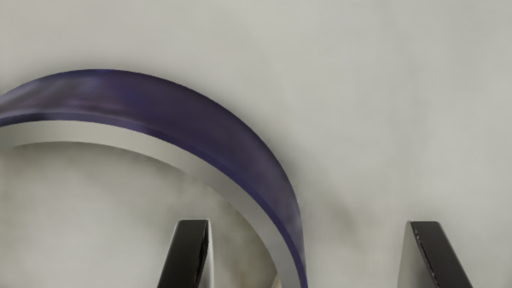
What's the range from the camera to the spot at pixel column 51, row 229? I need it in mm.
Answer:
Around 130 mm.
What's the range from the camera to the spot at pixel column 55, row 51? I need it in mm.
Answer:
Around 108 mm.
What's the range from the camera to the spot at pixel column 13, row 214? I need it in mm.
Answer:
Around 128 mm.
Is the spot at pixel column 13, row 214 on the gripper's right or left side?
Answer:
Left.
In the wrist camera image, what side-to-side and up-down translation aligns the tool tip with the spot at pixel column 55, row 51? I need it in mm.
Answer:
Left: 51 mm / up: 41 mm.
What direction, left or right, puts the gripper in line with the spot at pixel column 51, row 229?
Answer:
Left.
